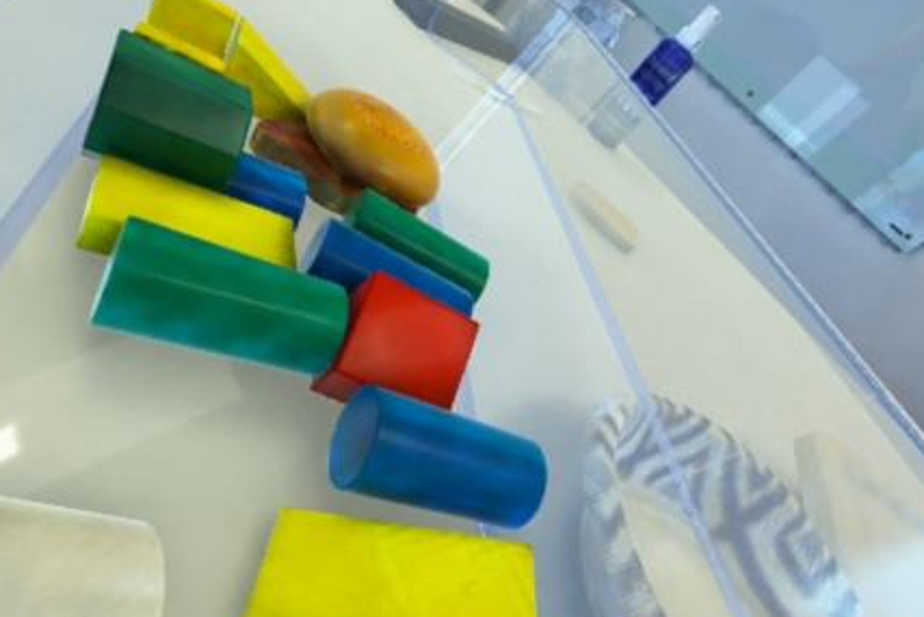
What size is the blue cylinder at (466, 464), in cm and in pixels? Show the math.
True size: about 6.4 cm
Edges: (333, 432), (545, 484)
Size in the image = sqrt((545 - 333)^2 + (484 - 432)^2) = 218 px
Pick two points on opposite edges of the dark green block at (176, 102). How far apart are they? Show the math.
True size: about 3.7 cm
Edges: (154, 170), (190, 60)
Size in the image = sqrt((190 - 154)^2 + (170 - 60)^2) = 116 px
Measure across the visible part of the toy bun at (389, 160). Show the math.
True size: about 7.1 cm
Edges: (320, 91), (432, 203)
Size in the image = sqrt((432 - 320)^2 + (203 - 91)^2) = 158 px
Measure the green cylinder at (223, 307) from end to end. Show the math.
True size: about 5.9 cm
Edges: (106, 268), (339, 346)
Size in the image = sqrt((339 - 106)^2 + (346 - 268)^2) = 246 px
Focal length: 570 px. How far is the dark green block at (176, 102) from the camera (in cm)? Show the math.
Depth = focal length * true size / size in the image = 570 * 3.7 / 116 = 18.2 cm
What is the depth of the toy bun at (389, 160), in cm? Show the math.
Depth = focal length * true size / size in the image = 570 * 7.1 / 158 = 25.6 cm
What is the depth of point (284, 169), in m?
0.216
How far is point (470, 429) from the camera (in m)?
0.162
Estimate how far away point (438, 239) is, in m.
0.225
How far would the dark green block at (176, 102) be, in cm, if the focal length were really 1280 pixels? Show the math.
Depth = focal length * true size / size in the image = 1280 * 3.7 / 116 = 40.8 cm
